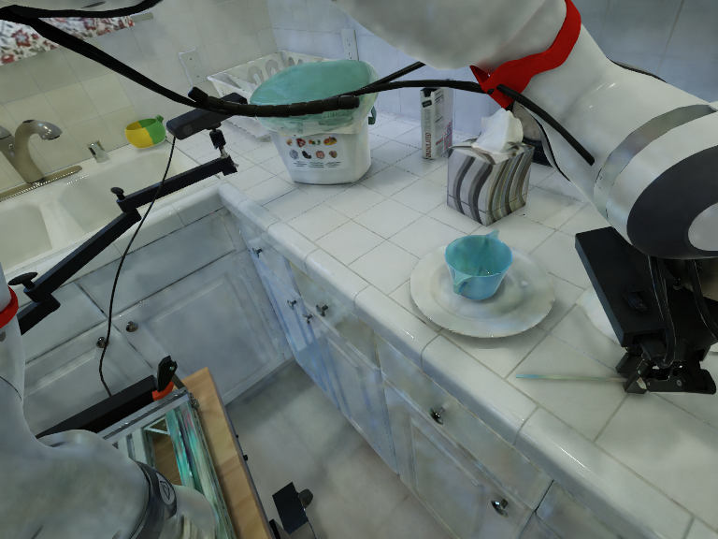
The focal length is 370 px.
measured depth of the yellow green container near <135, 136> ... 1271 millimetres
d_depth(the surface at <454, 99>, the striped tissue box near <492, 187>) ... 353 millimetres
the sugar carton near <442, 118> depth value ... 912 millimetres
range the surface at <156, 410> to the sugar carton near <442, 118> ... 871 millimetres
distance between the yellow green container near <135, 136> and the striped tissue box near <492, 187> ... 1218 millimetres
farther target (the surface at <156, 410>, the surface at <471, 506>) ... The surface at <471, 506>
range to the surface at <419, 123> ... 1149 millimetres
the surface at <710, 113> depth (from camera) ... 233 millimetres
